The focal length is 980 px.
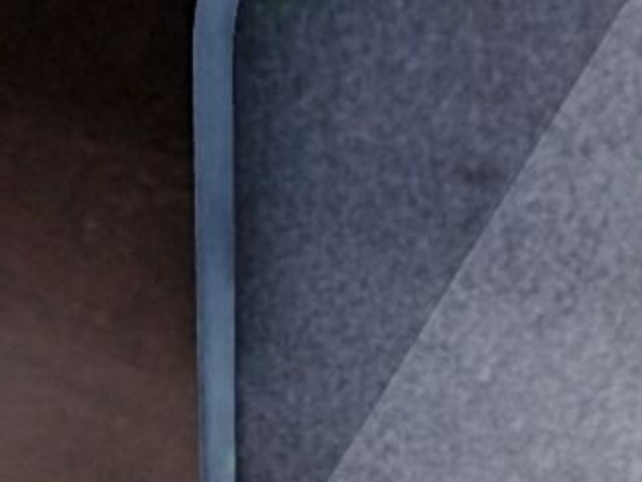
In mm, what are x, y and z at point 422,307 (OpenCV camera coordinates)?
(9, 6, 92)

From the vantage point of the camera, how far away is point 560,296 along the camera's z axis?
0.092 metres

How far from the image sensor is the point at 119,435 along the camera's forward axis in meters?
0.149

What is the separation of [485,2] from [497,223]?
20mm

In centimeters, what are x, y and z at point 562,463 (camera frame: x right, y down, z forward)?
(2.3, 2.1, 9.8)

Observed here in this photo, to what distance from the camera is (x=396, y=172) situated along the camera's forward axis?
3.43 inches

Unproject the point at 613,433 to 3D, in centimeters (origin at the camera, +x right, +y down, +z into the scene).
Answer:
(2.7, 1.8, 9.7)

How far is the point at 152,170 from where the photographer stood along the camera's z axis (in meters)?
0.134

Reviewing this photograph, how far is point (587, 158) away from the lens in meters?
0.088

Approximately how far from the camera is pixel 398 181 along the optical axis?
87 mm

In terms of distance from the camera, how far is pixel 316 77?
8.4cm

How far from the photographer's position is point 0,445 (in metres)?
0.147

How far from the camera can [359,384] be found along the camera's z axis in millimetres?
93
